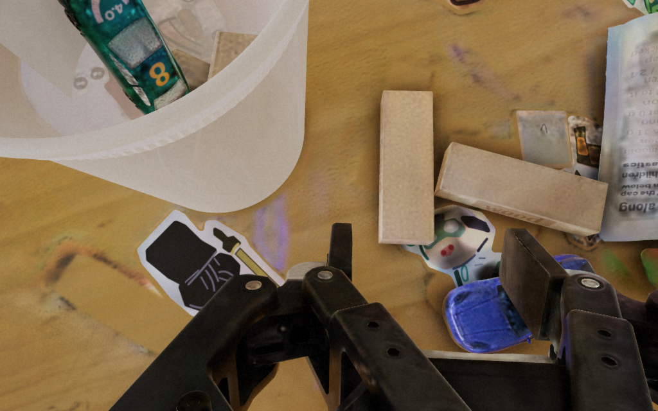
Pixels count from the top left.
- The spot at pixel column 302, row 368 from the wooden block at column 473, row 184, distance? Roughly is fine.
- roughly 5 inches
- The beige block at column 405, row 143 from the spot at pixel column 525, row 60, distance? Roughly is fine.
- roughly 3 inches
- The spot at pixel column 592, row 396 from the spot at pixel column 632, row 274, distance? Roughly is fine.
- roughly 7 inches
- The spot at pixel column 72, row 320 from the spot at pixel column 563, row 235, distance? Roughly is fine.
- roughly 10 inches
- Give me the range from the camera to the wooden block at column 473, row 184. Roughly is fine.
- 8 inches from the camera.
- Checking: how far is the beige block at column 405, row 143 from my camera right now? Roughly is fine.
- The beige block at column 405, row 143 sits about 9 inches away.
